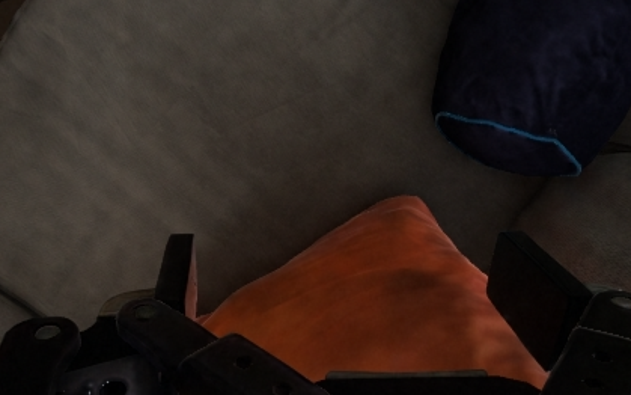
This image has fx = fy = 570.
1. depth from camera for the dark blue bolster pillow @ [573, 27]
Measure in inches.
22.4 in.
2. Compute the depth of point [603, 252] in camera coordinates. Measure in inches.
22.6 in.
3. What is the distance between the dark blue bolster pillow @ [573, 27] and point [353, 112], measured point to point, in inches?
8.9 in.
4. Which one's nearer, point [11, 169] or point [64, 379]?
Point [64, 379].
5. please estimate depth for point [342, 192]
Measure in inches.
26.1 in.
